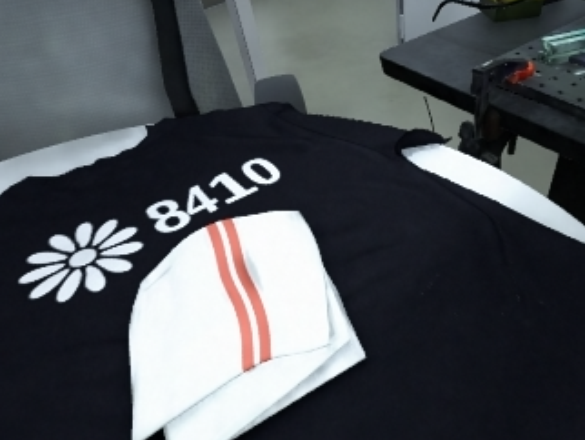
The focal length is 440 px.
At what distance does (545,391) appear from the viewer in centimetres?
25.8

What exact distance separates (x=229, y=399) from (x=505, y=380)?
0.194m

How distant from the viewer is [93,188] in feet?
1.883

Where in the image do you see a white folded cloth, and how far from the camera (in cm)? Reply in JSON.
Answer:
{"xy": [260, 346], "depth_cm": 32.6}

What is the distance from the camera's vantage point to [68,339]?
0.395m

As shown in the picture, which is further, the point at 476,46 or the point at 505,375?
the point at 476,46

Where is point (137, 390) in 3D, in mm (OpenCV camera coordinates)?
(-104, 121, 319)

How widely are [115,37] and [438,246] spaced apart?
18.78 inches

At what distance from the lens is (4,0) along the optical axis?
1.934 ft

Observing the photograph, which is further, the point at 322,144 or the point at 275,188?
the point at 322,144

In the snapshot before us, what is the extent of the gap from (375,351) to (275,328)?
0.078 metres

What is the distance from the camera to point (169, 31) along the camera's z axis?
638 millimetres

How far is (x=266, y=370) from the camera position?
0.312m

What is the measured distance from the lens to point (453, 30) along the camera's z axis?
698mm

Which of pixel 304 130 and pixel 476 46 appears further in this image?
pixel 476 46

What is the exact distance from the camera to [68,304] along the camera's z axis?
42.8 centimetres

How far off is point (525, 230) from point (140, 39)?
52.4cm

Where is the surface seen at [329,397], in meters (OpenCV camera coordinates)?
(0.027, 0.126, 0.296)
